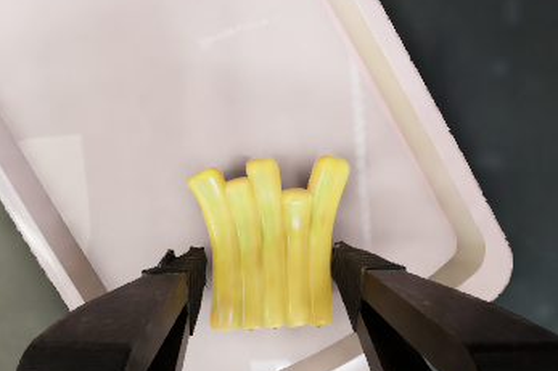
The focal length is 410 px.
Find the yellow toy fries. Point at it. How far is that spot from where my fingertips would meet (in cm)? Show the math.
Where the fingertips would meet: at (270, 251), depth ~ 14.8 cm
Yellow toy fries: at (256, 225), depth ~ 14.1 cm
Forward = object depth - fingertip depth = 14.1 - 14.8 = -0.7 cm
Right of the fingertips ~ -0.5 cm
Down from the fingertips ~ -1.0 cm
Straight-line distance = sqrt(forward**2 + right**2 + down**2) = sqrt((-0.7)**2 + (-0.5)**2 + (-1.0)**2) = 1.3 cm
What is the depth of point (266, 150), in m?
0.153
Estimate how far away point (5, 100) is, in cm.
15.4
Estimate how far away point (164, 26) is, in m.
0.150
